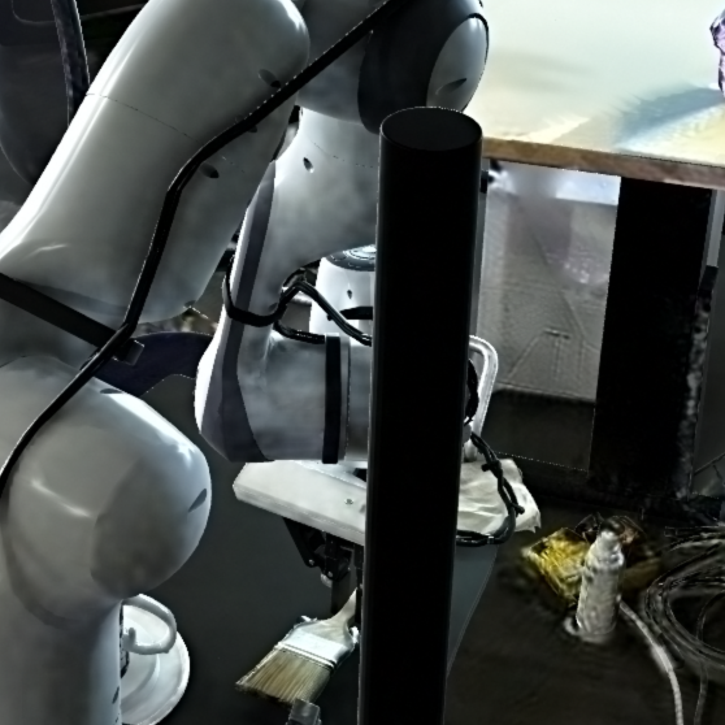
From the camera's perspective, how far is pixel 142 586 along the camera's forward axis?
1.14 m

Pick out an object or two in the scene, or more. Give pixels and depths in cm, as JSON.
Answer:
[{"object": "paint brush", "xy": [316, 654], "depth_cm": 177.3}]

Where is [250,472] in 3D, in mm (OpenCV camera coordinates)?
(-89, 87, 1695)

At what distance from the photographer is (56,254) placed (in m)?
1.16

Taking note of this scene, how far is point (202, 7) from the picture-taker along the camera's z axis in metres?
1.18

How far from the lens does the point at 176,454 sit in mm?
1131

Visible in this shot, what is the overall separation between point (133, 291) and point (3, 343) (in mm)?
78

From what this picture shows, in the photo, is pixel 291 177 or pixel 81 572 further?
pixel 291 177

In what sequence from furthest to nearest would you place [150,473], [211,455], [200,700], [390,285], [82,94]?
[82,94] > [211,455] > [200,700] > [150,473] > [390,285]

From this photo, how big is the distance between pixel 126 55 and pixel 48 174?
0.260 feet

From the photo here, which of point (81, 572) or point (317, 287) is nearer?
point (81, 572)

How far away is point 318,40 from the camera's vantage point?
124.5cm

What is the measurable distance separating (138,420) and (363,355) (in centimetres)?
45.5

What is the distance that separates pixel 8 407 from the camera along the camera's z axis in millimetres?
1145

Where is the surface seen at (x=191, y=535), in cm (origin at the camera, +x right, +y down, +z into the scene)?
(-9.2, 9.3, 114.4)

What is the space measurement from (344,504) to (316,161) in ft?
1.13

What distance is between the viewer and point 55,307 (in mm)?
1165

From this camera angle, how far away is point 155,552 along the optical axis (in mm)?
1126
